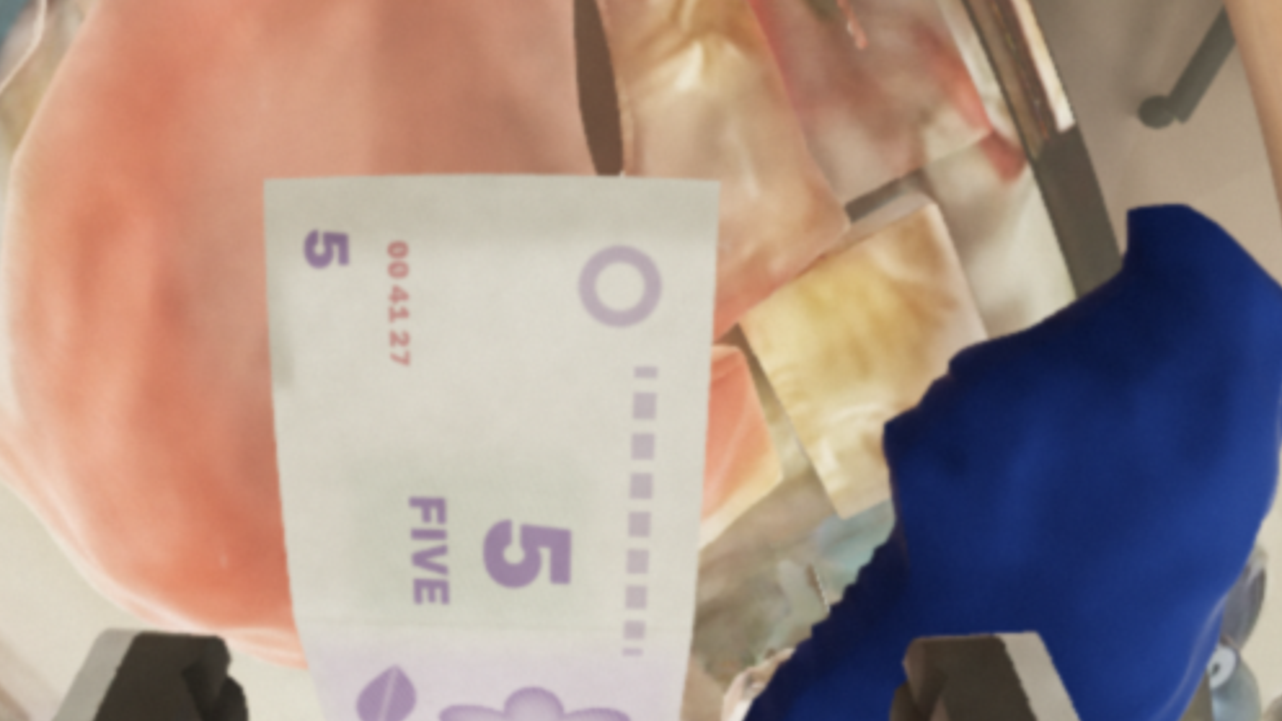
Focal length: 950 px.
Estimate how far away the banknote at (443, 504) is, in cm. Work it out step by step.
Physical span ≈ 6.3 cm
Edges: (282, 502), (700, 509)
Span in the image = √((700 - 282)² + (509 - 502)²) = 418 px
Depth = focal length · physical span / span in the image = 950 · 6.3 / 418 = 14.3 cm
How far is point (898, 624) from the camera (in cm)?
13.6
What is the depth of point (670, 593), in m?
0.144
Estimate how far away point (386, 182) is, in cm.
12.2
